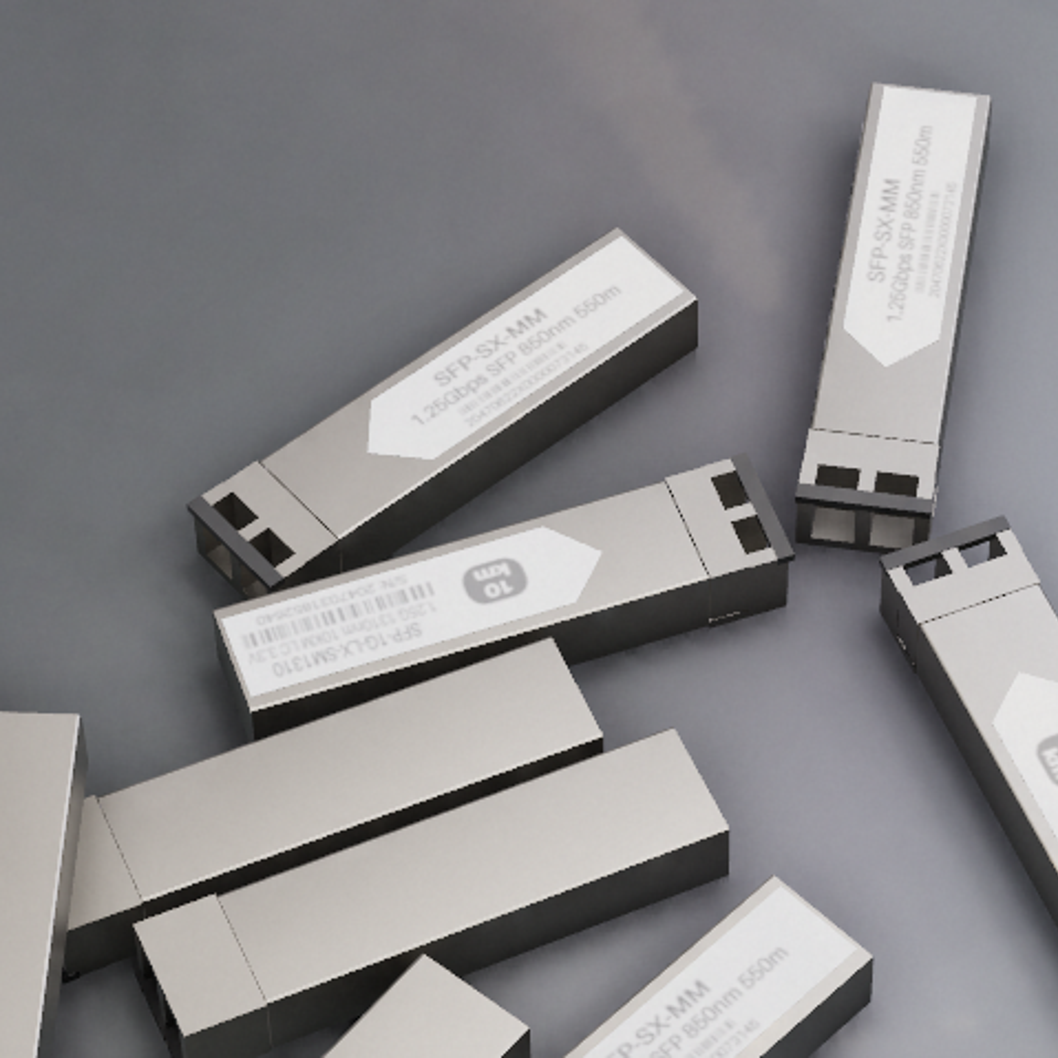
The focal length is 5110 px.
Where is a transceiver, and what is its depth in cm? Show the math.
Position in the image: (886, 246)
Edges: (830, 310), (960, 329)
Span in the image = √((960 - 830)² + (329 - 310)²) = 131 px
True span ≈ 1.4 cm
Depth = focal length × true span / span in the image = 5110 × 1.4 / 131 = 54.6 cm
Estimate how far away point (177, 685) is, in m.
0.52
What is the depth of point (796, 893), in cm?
48.9
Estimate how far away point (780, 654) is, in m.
0.52
